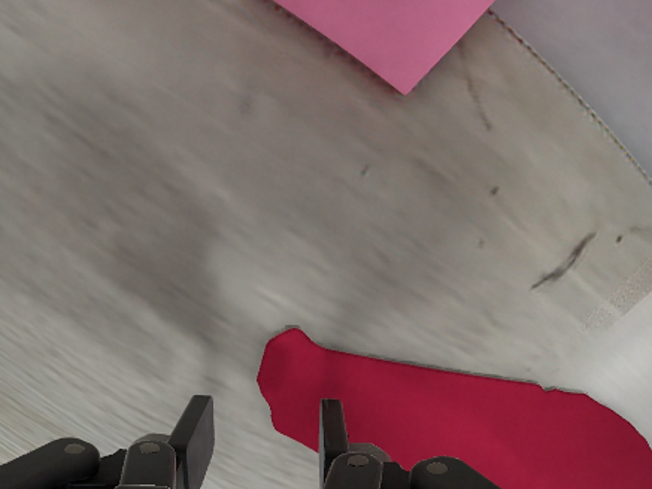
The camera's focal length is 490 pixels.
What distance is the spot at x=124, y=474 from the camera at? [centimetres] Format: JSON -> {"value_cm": 9.5}
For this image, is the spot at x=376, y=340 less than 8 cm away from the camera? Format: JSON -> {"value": false}
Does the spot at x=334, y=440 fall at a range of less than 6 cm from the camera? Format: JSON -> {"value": false}
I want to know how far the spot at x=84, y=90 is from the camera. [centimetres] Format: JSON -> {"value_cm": 13.4}
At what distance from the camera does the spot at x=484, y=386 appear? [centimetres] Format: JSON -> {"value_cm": 17.7}
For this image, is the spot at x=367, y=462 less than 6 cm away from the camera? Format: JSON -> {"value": false}
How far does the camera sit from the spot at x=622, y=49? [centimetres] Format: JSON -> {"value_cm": 10.5}
